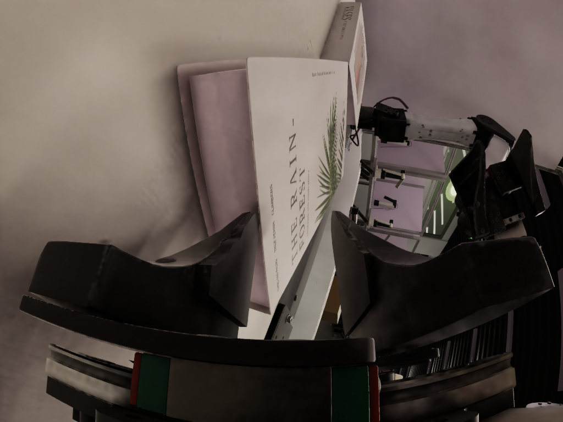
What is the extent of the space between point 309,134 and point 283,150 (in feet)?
0.17

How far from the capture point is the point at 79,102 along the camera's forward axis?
0.242 ft

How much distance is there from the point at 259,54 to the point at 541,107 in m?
1.06

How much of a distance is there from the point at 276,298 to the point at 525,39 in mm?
1006

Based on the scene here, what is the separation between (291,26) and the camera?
23.1cm

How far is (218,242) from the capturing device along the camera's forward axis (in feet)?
0.32

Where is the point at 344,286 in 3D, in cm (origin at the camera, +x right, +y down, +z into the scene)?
(2.9, 3.5, 11.6)

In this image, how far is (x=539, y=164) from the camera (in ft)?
2.39

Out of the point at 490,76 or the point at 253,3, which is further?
the point at 490,76

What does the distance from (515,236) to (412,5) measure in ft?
2.35

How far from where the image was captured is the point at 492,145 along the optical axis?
1.519 feet

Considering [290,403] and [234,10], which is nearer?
[290,403]

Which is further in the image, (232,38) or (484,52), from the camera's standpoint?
(484,52)

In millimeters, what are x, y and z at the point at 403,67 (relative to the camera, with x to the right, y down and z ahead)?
(414, -489, 739)

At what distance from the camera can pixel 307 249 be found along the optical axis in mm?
455

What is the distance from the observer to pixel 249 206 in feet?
0.50

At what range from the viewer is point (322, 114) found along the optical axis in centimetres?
23.0
